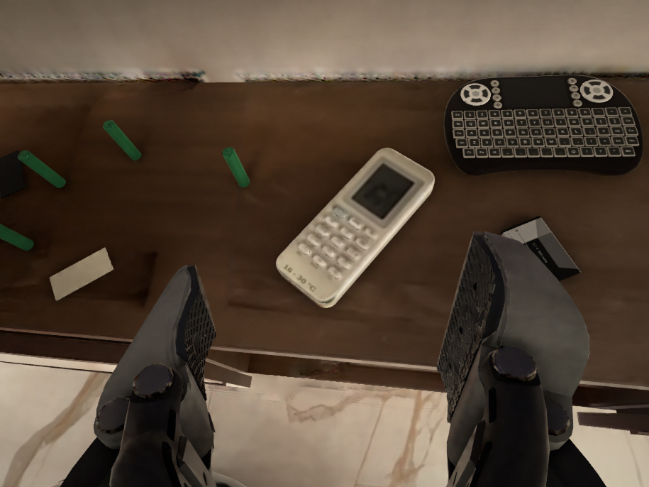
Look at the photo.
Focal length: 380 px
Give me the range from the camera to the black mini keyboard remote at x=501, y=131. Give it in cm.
Approximately 31.2 cm.
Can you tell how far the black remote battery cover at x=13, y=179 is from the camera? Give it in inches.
Approximately 14.6 in.
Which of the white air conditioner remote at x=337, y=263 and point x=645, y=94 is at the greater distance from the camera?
Point x=645, y=94.
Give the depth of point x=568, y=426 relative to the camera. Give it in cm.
Approximately 7.7 cm.
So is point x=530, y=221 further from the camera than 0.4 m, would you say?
No.
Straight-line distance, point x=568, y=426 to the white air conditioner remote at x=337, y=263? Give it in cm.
Approximately 20.9 cm.
